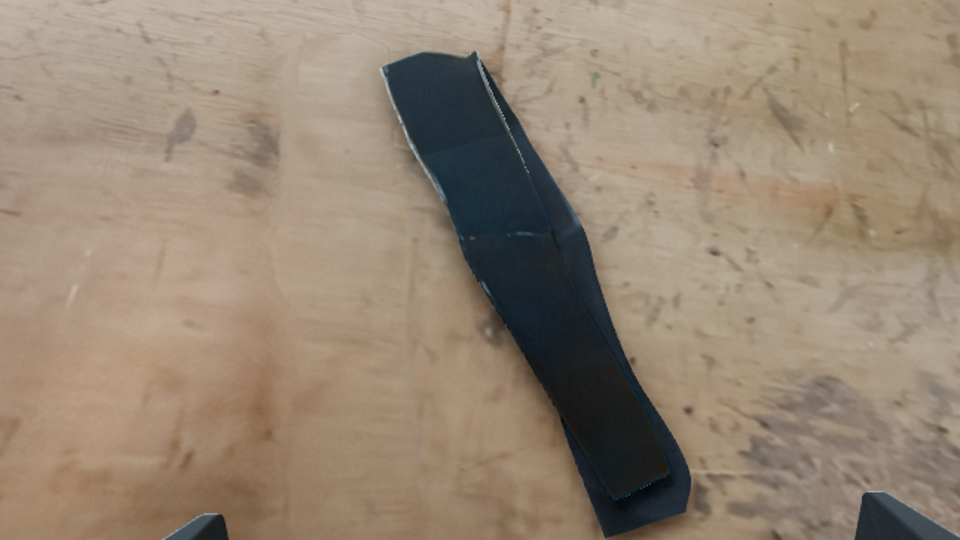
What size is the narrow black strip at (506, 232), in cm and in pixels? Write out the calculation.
Actual size ~ 19.8 cm
Endpoints: (421, 52), (631, 493)
Apparent size = sqrt((631 - 421)**2 + (493 - 52)**2) = 488 px
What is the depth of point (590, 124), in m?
0.336
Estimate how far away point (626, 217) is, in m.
0.315
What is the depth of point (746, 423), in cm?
28.1
